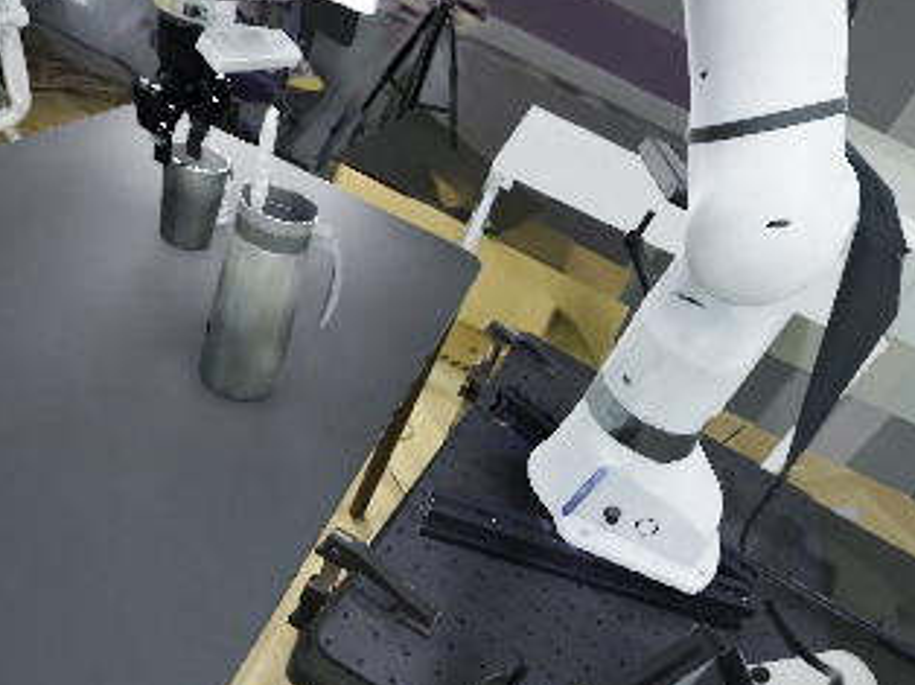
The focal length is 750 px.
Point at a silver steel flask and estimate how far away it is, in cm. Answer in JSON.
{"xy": [295, 228], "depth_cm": 73.1}
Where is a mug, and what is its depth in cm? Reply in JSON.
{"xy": [185, 173], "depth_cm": 96.4}
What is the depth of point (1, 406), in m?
0.725
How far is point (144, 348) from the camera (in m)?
0.862
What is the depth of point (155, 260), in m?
0.999
